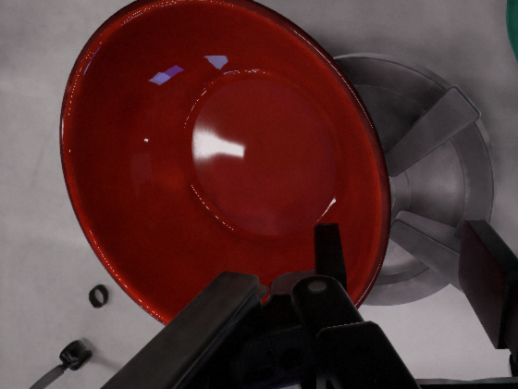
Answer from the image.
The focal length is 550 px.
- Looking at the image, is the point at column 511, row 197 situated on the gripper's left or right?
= right
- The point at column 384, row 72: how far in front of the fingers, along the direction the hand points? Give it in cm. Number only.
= 10.2
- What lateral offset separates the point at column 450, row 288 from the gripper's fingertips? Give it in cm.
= right 4.9
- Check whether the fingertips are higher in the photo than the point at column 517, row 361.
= yes
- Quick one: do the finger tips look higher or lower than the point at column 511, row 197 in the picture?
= lower
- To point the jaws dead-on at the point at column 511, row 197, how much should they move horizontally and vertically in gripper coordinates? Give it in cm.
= right 7.0, down 1.7
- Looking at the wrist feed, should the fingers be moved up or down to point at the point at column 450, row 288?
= down
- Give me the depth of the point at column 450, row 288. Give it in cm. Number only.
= 28.8
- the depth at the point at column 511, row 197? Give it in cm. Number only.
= 25.8
